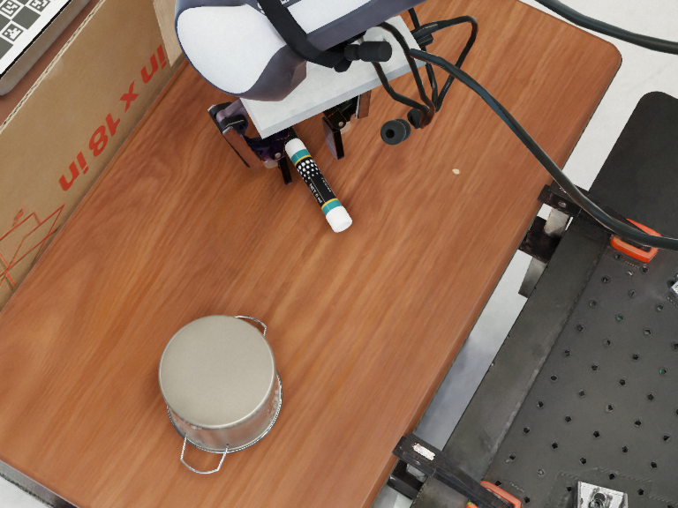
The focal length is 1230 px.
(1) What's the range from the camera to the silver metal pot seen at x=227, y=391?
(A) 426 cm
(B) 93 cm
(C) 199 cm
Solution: B
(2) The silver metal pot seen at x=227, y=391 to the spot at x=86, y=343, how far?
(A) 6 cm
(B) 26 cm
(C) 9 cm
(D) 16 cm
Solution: D
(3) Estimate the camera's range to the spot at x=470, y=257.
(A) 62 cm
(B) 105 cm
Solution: B
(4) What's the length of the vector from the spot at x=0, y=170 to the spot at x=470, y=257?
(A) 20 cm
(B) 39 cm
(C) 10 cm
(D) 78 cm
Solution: B
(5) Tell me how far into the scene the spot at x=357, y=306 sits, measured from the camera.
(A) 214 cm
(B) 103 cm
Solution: B
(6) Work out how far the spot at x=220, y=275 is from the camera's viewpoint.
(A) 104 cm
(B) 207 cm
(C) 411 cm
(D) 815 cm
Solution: A
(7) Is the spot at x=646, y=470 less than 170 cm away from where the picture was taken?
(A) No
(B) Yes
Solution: B
